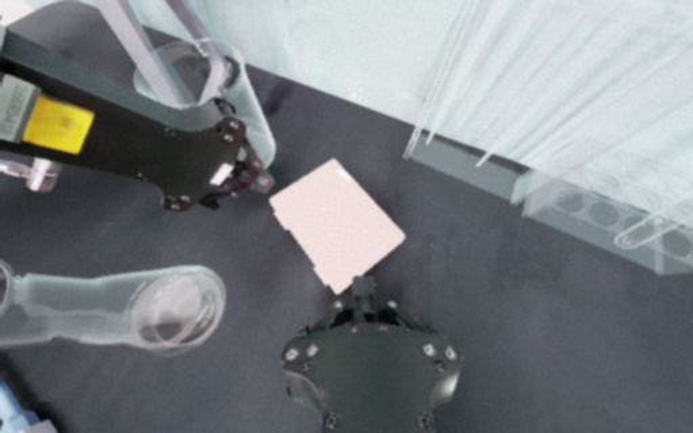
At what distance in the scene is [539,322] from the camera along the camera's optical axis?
0.228 metres

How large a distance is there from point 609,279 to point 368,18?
40.2cm

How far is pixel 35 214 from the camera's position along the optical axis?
0.871 ft

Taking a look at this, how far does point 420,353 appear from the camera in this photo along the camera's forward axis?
4.27 inches

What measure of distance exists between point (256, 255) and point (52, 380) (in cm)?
20.9

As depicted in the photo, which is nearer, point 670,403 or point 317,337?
point 317,337

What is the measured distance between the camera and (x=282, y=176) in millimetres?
291

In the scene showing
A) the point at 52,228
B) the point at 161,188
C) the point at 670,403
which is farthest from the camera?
the point at 52,228

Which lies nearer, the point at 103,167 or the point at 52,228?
the point at 103,167

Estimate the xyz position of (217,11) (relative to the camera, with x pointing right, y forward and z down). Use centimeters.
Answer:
(-19.5, 32.6, -30.9)

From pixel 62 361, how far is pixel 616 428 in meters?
0.521

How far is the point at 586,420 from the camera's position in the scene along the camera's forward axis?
198 mm

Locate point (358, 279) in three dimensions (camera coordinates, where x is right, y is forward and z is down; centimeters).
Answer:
(0.9, 16.6, 4.8)

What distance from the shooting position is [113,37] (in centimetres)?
39.9

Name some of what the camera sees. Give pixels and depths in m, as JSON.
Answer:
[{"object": "translucent tube", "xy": [644, 84], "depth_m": 0.147}, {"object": "pink pipette tip box", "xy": [347, 233], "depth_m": 0.205}, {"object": "low clear rack", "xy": [613, 217], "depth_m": 0.267}, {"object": "erlenmeyer flask", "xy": [98, 315], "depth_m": 0.129}]

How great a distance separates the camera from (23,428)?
176 mm

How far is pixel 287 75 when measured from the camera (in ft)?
1.207

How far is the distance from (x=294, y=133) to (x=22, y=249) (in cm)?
34.4
